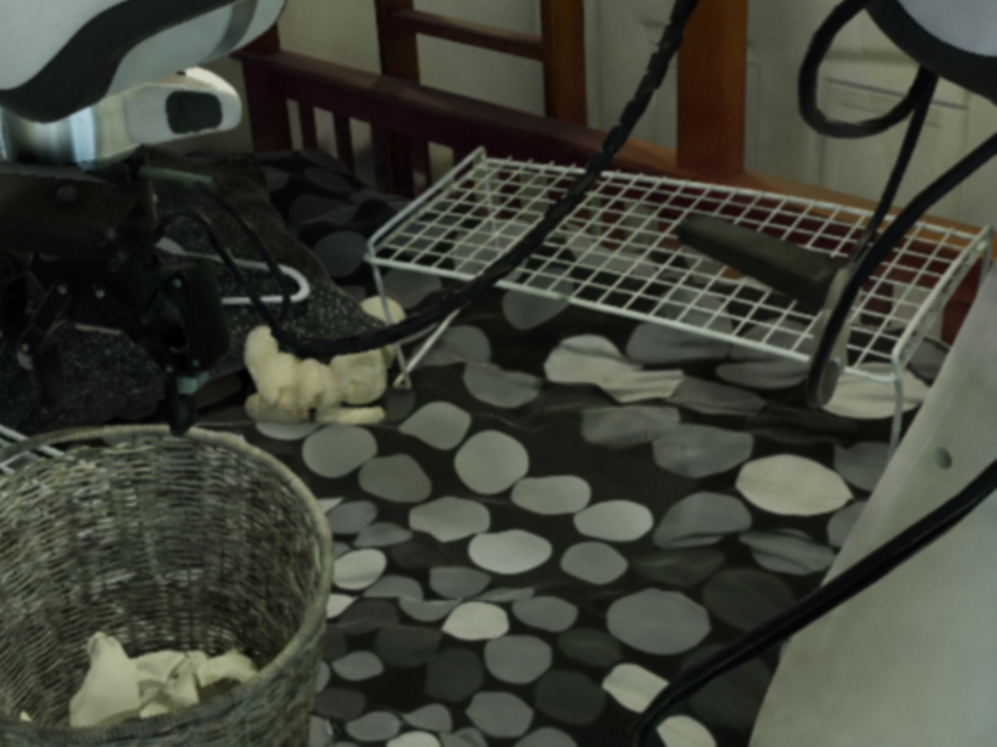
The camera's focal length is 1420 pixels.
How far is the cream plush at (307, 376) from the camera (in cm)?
156.6
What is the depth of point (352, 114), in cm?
229.6
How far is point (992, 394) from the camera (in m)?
0.496
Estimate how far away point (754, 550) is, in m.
1.283
